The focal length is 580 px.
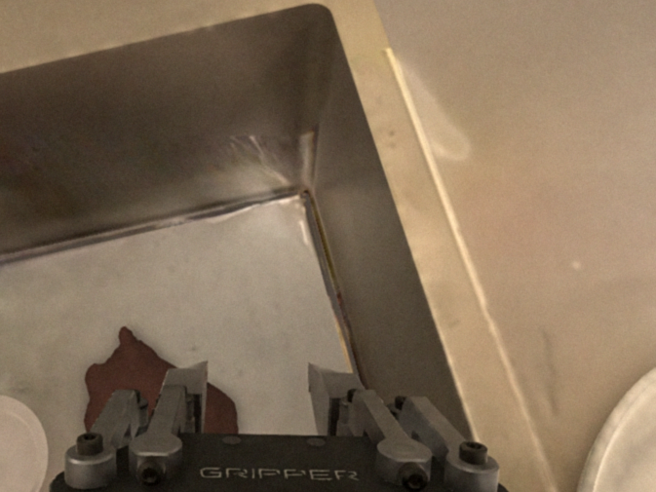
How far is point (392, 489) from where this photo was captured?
4.64 inches

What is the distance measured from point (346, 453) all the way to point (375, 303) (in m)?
0.24

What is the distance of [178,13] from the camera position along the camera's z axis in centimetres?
32.6

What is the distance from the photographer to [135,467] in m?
0.11

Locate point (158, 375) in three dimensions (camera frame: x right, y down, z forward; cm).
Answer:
(-13.4, 10.2, 43.5)

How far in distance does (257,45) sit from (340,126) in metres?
0.07

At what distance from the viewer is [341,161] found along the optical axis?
0.38m

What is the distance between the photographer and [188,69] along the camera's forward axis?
0.35m

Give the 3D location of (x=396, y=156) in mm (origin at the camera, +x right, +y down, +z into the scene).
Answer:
(32, -44, 298)

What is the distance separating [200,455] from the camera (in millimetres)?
124

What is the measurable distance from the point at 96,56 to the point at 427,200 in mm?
198

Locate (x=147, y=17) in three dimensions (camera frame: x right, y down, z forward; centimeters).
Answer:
(-10.3, -13.0, 32.4)

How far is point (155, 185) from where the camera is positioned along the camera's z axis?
17.63 inches

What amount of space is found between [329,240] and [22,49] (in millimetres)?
259

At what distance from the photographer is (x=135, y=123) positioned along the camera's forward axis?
1.236ft

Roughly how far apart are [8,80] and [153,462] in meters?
0.29

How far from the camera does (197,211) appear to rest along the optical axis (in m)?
0.50

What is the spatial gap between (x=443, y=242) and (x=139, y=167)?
245 mm
